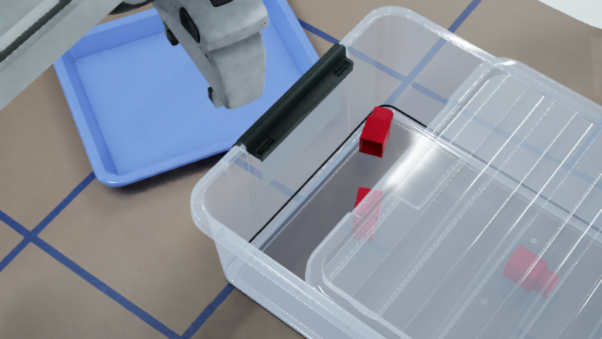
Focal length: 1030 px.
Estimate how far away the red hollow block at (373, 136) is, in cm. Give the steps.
Physical size ~ 6.5 cm
Opposite edges: (368, 154), (384, 107)
Apparent size = sqrt((384 - 368)**2 + (154 - 107)**2) = 50 px
Depth = focal length * physical size / apparent size = 1030 * 6.5 / 50 = 133.9 cm
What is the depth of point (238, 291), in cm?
123.0
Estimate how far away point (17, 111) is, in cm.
138.3
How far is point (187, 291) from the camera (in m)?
1.231
